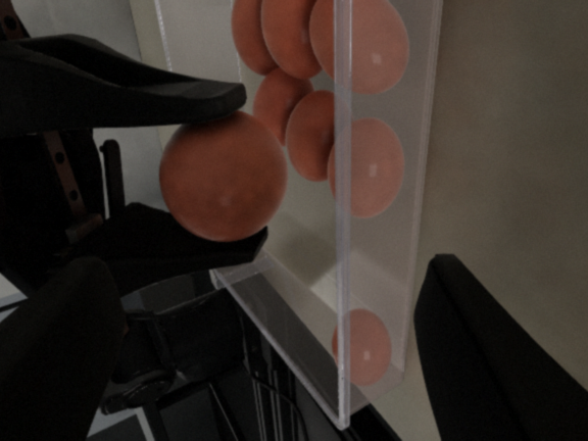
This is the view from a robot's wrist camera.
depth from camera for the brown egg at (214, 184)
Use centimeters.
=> 11.5 cm
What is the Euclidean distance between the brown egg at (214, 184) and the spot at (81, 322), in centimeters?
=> 5.1 cm
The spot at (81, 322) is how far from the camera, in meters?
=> 0.075 m
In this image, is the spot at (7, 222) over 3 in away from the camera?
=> yes
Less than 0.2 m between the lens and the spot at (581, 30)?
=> yes
